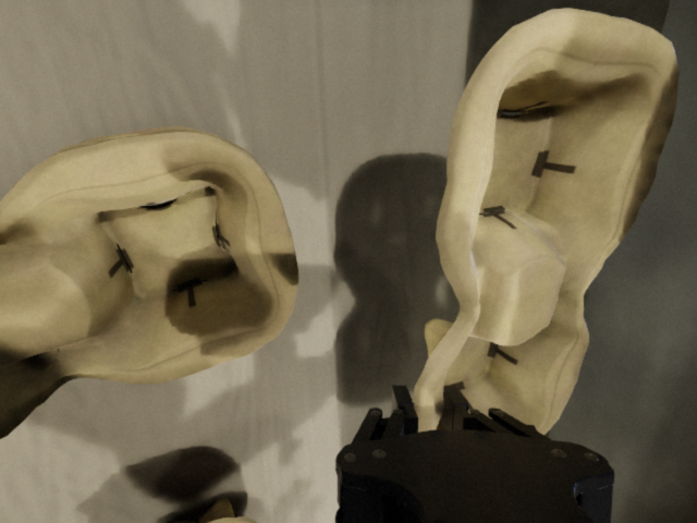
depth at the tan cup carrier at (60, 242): 15 centimeters
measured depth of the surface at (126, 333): 17 centimeters
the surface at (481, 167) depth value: 12 centimeters
